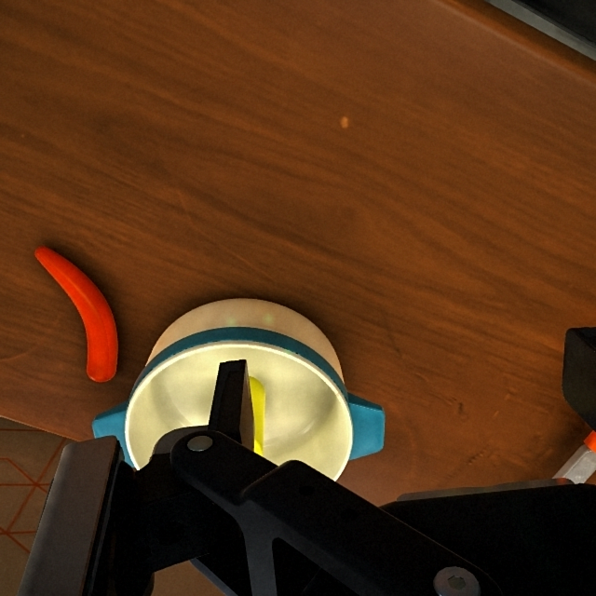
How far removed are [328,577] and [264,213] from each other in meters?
0.254

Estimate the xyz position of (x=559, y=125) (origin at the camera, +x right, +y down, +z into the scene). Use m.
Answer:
(0.131, -0.087, 0.305)

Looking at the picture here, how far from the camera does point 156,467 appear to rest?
120 millimetres

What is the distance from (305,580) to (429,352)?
0.275 metres

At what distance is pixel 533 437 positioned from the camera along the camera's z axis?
15.71 inches

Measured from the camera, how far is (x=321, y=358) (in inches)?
12.34

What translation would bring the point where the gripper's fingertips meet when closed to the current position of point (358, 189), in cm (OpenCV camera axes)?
(0.4, -7.3, 14.4)

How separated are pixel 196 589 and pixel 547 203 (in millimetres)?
315

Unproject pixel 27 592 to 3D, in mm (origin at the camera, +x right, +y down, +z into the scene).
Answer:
(-35, 39, 79)

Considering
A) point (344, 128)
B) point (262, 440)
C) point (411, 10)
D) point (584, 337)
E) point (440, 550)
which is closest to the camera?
point (440, 550)

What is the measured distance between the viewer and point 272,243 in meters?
0.332

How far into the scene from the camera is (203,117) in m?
0.300

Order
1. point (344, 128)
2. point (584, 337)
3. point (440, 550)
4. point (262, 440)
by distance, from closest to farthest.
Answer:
point (440, 550) → point (584, 337) → point (344, 128) → point (262, 440)

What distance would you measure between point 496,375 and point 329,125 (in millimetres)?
187

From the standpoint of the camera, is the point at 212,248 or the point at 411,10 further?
the point at 212,248

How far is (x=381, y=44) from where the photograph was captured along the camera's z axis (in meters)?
0.286

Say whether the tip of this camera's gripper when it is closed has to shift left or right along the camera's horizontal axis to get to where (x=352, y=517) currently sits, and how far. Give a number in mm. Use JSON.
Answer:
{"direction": "left", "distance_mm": 20}

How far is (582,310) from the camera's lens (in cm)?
35.5

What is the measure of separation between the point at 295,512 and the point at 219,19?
25.1 centimetres

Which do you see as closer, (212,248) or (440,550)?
(440,550)

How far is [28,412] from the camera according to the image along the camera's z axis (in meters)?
0.381

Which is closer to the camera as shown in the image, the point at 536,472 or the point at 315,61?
the point at 315,61

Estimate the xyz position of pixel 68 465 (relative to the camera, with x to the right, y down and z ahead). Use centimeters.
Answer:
(-4.0, 2.9, 10.5)

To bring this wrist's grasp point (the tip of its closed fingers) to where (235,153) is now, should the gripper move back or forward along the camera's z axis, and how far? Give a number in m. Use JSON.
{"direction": "forward", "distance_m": 0.134}

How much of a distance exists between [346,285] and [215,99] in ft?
0.403

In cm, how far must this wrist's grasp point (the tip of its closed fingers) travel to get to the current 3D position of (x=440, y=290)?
18.1

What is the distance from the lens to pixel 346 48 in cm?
28.7
